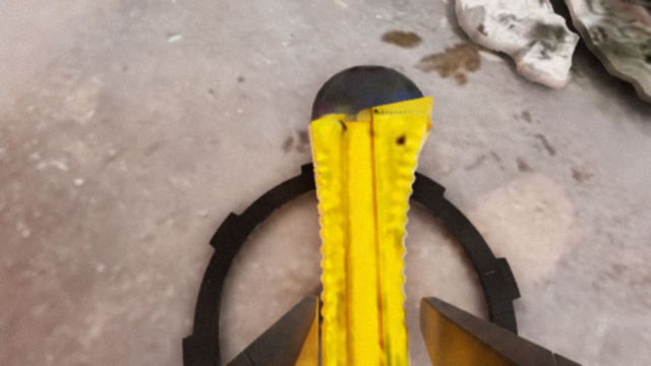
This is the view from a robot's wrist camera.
depth to the black clutch plate at 226,246	0.11 m.
the black clutch plate at 226,246 to the white rag at 532,52 straight line	0.16 m.
the yellow utility knife at 366,269 range from camera	0.08 m.
Euclidean distance the surface at 401,107 to the surface at 378,227	0.04 m.
